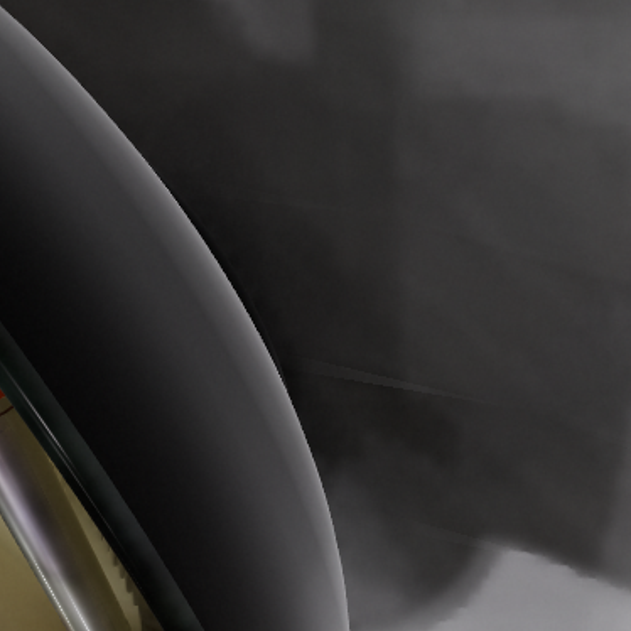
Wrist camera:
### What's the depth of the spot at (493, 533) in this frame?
Seen from the camera, the spot at (493, 533) lies at a depth of 0.13 m.

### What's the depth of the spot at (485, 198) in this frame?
Seen from the camera, the spot at (485, 198) lies at a depth of 0.11 m.

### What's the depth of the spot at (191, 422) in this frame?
Seen from the camera, the spot at (191, 422) lies at a depth of 0.07 m.

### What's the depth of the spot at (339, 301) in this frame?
Seen from the camera, the spot at (339, 301) lies at a depth of 0.13 m.

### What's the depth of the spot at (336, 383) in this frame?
Seen from the camera, the spot at (336, 383) lies at a depth of 0.14 m.

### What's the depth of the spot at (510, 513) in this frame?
Seen from the camera, the spot at (510, 513) lies at a depth of 0.13 m.

